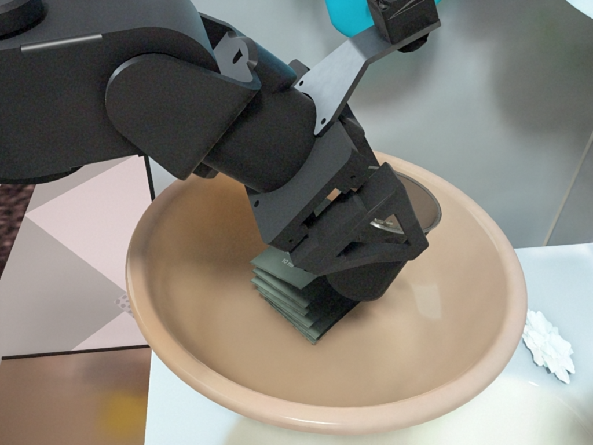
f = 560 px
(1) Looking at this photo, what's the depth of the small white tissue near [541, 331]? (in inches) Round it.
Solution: 19 inches
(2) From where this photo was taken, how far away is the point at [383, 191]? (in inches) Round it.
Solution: 11 inches
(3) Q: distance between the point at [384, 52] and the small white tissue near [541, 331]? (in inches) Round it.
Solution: 13 inches
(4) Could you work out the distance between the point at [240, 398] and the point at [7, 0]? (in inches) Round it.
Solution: 9 inches
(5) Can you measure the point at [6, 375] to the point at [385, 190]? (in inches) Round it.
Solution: 55 inches
